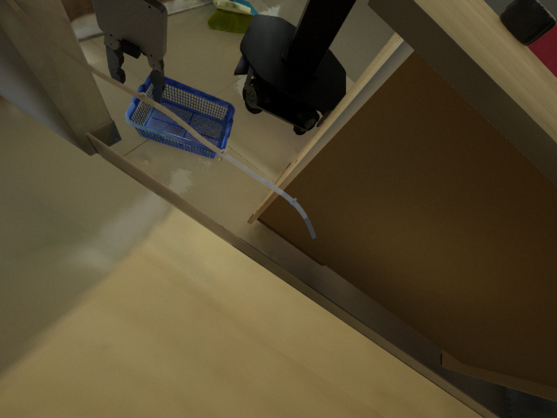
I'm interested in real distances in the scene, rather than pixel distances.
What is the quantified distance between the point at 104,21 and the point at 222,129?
1.485 ft

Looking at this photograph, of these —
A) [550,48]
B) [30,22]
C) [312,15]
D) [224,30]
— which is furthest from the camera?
[224,30]

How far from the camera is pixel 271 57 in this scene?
829mm

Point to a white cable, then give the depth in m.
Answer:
[128, 90], 0.349 m

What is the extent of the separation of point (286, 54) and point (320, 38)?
0.515ft

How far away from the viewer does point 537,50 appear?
0.864 meters

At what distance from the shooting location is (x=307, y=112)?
3.164 feet

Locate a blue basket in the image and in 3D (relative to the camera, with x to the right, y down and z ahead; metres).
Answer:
(196, 92), at (-0.340, -0.481, 0.812)

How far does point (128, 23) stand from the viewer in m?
0.513

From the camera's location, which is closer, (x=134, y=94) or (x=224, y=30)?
(x=134, y=94)

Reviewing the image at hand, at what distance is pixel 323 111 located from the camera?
0.843 m

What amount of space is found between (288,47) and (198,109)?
1.618 feet

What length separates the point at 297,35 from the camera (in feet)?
2.548

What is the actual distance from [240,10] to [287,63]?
2.221 feet

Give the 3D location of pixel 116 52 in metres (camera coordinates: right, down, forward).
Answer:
(-0.480, -0.463, 0.583)

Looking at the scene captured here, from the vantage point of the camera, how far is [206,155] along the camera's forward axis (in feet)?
2.699

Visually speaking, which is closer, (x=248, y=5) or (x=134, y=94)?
(x=134, y=94)

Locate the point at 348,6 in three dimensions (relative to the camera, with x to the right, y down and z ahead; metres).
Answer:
(0.242, -0.700, 0.679)

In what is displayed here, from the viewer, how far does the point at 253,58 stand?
77.9 cm
